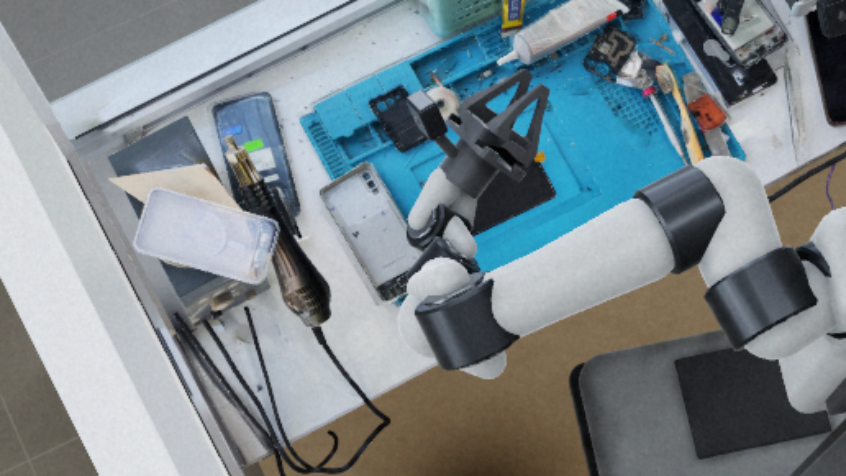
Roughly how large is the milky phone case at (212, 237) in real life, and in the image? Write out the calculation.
Physical size ≈ 15.1 cm
Edges: (141, 217), (272, 254)
Size in pixels = sqrt((272 - 141)^2 + (254 - 217)^2) = 136 px
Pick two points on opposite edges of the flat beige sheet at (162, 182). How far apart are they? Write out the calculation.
Physical size ≈ 12.9 cm
Edges: (108, 179), (224, 187)
Size in pixels = sqrt((224 - 108)^2 + (187 - 179)^2) = 116 px
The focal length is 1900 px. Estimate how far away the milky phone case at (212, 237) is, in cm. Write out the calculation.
Distance = focal length * physical size / size in pixels = 1900 * 15.1 / 136 = 211.0 cm
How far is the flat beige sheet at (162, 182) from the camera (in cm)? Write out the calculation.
Distance = focal length * physical size / size in pixels = 1900 * 12.9 / 116 = 211.3 cm
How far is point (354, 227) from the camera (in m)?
2.29
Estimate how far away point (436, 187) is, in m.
2.09
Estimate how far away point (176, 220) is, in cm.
210.1
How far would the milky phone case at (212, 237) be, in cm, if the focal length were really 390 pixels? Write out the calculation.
Distance = focal length * physical size / size in pixels = 390 * 15.1 / 136 = 43.3 cm
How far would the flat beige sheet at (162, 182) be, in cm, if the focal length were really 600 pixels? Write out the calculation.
Distance = focal length * physical size / size in pixels = 600 * 12.9 / 116 = 66.7 cm
